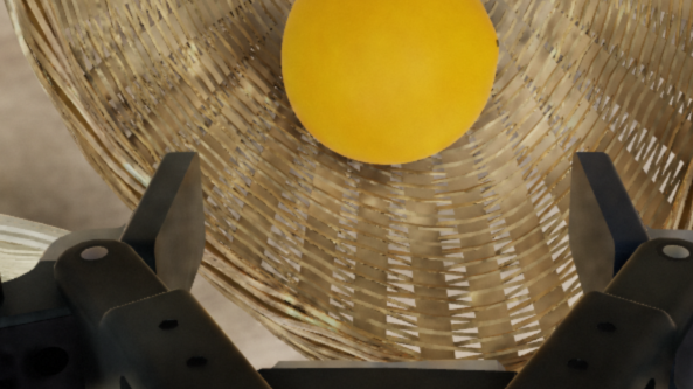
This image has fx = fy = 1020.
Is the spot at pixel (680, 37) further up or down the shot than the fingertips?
up
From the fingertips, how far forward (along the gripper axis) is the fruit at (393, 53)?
44 millimetres
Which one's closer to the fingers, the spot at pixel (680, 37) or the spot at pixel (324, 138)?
the spot at pixel (324, 138)
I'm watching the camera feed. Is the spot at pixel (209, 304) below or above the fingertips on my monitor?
below
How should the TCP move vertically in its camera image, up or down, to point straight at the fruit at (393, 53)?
up
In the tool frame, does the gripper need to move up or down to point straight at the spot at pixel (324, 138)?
down
